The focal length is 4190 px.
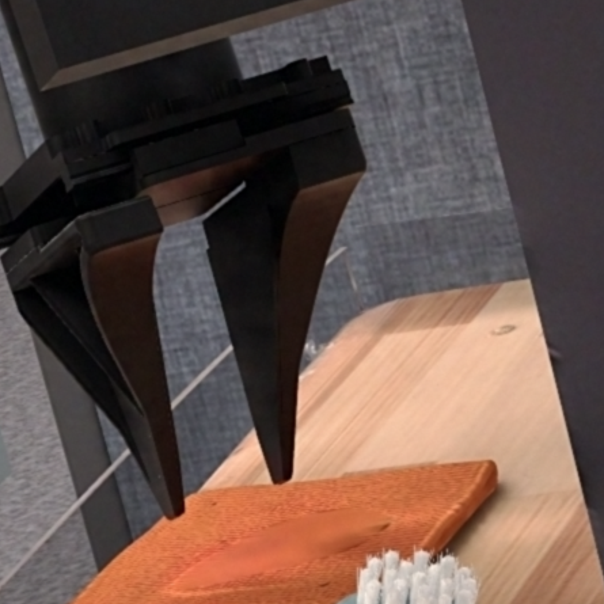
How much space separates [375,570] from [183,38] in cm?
14.5

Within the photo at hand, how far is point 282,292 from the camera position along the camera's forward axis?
44.78 inches

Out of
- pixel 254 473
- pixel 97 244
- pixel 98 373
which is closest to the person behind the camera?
pixel 97 244

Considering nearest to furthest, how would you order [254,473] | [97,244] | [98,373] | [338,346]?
[97,244], [98,373], [254,473], [338,346]

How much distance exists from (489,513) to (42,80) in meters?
0.217

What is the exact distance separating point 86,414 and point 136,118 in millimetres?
436

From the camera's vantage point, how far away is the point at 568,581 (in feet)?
3.686

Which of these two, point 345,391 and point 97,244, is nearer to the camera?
point 97,244

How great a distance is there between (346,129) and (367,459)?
192mm

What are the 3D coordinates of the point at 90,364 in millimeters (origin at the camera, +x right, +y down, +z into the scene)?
(-59, 17, 1173)

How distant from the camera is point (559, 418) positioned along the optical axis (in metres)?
1.260

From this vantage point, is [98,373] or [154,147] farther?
[98,373]

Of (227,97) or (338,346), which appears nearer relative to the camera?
(227,97)

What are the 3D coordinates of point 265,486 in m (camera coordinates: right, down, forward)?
(-0.011, 0.055, 1.242)

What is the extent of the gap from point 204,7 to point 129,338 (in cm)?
11.6

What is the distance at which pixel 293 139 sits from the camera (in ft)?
3.597

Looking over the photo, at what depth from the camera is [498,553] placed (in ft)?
3.803

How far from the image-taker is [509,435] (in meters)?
1.257

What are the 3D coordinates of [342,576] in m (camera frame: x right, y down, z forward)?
(0.011, 0.075, 1.149)

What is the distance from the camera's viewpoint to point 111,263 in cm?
109.4

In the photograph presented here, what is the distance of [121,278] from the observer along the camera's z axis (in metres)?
1.104

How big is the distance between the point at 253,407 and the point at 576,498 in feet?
0.312

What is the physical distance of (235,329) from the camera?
3.875 feet
